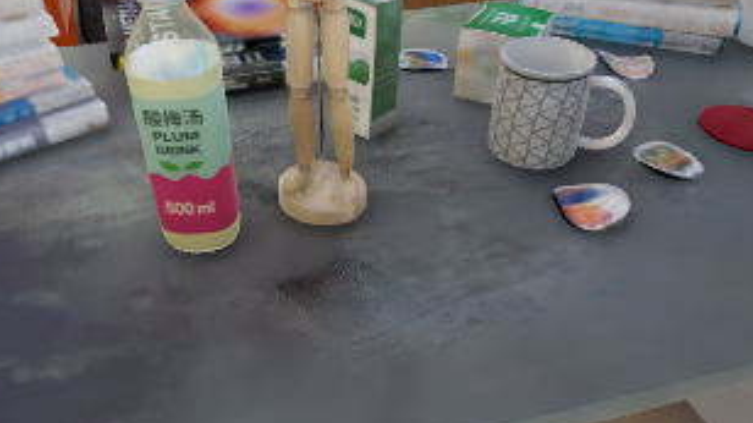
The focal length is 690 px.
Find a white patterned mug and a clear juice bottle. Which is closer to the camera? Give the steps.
White patterned mug: pixel (531, 140), depth: about 58.6 cm
Clear juice bottle: pixel (191, 81), depth: about 42.8 cm
Comparison: 42.8 < 58.6
Closer: clear juice bottle
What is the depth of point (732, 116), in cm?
67.1
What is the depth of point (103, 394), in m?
0.417
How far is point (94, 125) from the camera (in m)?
0.652
